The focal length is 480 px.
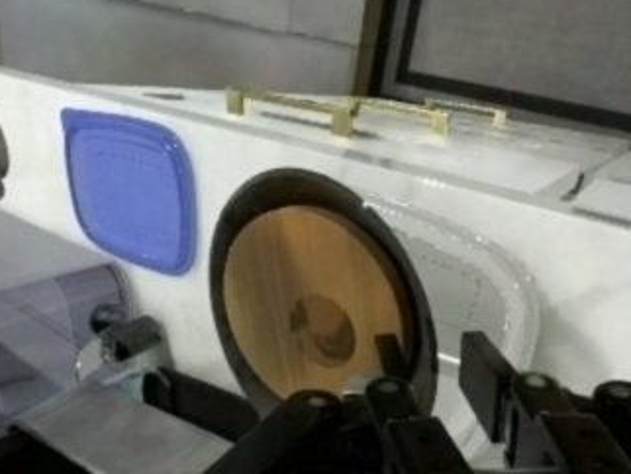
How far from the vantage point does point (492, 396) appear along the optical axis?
127mm

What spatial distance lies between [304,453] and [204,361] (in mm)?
315

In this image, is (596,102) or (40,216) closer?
(40,216)

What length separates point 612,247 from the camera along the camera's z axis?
0.213 meters

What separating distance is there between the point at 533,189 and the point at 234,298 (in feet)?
0.635

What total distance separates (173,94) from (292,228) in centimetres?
46.3

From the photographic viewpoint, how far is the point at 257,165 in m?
0.328

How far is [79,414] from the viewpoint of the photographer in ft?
1.115

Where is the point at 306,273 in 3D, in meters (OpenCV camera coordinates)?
(-0.003, 0.018, 0.203)

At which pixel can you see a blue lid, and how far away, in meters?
[104,171], 0.428 meters

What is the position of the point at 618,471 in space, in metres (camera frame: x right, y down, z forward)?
(0.054, 0.042, 0.077)

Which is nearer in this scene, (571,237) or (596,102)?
(571,237)

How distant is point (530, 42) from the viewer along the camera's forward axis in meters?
1.069

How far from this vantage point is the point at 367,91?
131.6cm

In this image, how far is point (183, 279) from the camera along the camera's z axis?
39.9 cm

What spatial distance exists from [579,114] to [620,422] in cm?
107.9

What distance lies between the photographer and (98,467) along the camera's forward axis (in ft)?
0.924
